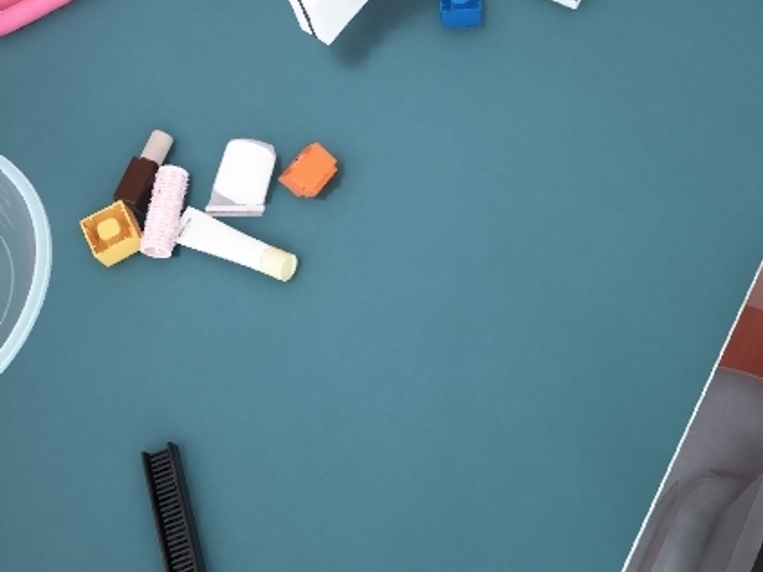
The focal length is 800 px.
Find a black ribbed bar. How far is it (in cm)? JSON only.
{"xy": [186, 545], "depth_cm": 49.1}
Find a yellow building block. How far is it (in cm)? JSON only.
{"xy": [119, 240], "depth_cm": 56.7}
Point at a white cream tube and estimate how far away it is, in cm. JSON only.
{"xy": [199, 237], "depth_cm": 57.0}
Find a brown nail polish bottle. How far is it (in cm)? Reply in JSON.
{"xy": [136, 186], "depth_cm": 57.8}
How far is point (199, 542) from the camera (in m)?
0.498
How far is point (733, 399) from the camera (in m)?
0.986
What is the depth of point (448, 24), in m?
0.634
